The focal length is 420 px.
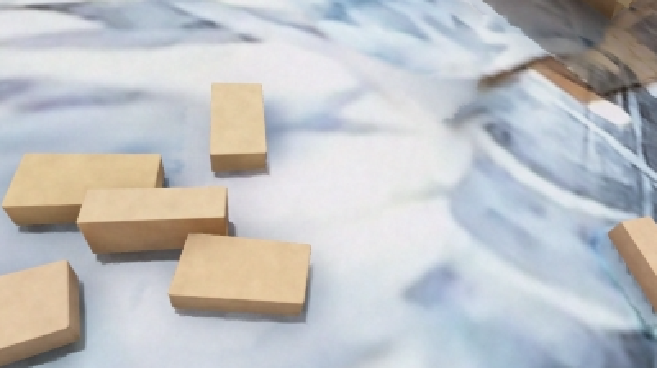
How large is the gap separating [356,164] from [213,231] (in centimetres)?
3.4

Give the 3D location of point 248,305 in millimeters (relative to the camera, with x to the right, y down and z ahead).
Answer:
(-11, 18, 74)

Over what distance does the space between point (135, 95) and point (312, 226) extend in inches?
1.91

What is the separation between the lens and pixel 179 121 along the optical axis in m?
0.098

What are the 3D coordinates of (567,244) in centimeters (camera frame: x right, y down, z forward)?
(5.6, 1.4, 9.2)

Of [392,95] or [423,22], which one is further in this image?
[423,22]

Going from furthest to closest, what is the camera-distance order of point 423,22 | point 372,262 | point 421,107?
point 423,22, point 421,107, point 372,262

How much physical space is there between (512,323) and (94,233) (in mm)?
73

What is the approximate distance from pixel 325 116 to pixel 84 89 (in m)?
0.050

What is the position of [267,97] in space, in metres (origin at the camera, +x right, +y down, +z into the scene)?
(-0.013, -0.021, 0.105)

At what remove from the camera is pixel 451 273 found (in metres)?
0.085

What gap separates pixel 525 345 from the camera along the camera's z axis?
78mm

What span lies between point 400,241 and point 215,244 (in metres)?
0.035

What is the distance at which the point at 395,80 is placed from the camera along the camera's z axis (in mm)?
115

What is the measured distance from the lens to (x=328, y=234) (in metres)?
0.087

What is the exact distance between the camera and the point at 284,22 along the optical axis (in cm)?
12.2

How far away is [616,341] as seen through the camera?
0.080 m

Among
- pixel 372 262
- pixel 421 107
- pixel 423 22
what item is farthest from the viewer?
pixel 423 22

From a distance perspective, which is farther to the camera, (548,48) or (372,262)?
(548,48)

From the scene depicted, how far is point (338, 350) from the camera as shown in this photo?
7.5 cm

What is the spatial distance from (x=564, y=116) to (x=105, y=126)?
0.118 meters

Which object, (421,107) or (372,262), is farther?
(421,107)

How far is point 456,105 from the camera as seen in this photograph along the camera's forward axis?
0.113 m
